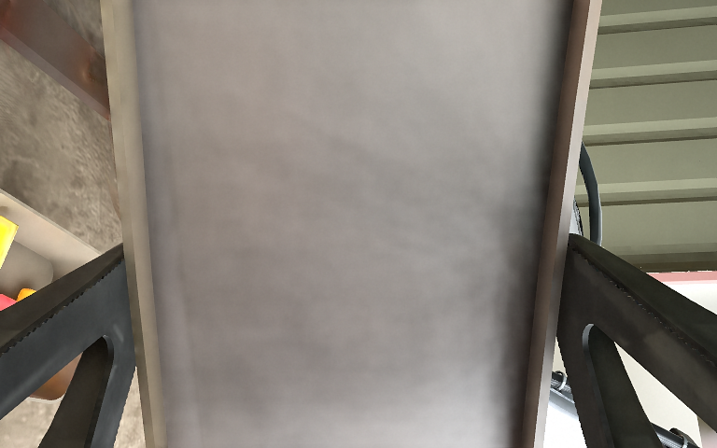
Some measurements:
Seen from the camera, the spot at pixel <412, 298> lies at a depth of 10.4 cm.
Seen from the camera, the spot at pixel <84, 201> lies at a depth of 32.9 cm.
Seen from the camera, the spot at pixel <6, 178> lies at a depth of 26.6 cm.
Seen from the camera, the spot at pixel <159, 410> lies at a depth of 10.6 cm.
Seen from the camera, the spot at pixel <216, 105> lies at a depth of 9.4 cm.
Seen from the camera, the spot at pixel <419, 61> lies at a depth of 9.3 cm.
